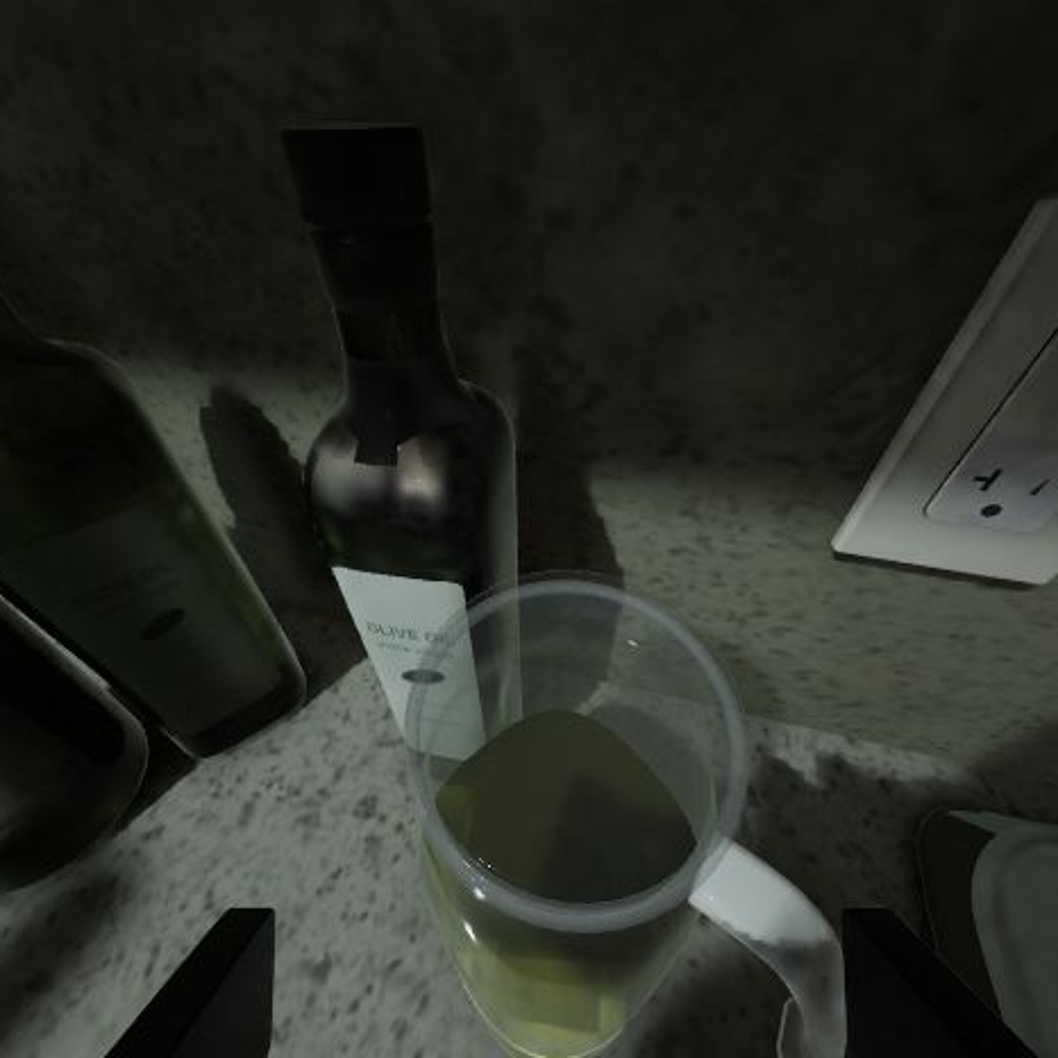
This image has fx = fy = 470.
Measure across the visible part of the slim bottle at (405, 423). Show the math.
Real span ≈ 5.2 cm
Edges: (320, 429), (508, 416)
Apparent span = sqrt((508 - 320)^2 + (429 - 416)^2) = 188 px
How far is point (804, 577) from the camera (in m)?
0.203
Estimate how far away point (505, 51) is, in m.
0.119
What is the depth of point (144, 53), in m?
0.139
